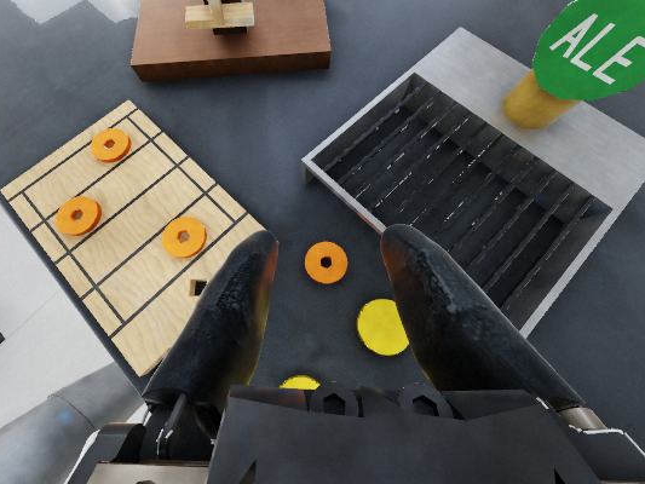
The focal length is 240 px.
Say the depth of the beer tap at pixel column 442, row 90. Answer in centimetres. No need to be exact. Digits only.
17

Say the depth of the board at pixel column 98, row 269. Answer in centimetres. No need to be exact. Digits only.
13

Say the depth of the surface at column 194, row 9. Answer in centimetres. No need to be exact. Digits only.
15

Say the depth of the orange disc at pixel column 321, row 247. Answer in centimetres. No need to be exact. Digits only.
15

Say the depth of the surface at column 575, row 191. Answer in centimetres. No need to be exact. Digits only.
16

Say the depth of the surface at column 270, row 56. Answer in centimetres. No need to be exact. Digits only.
18

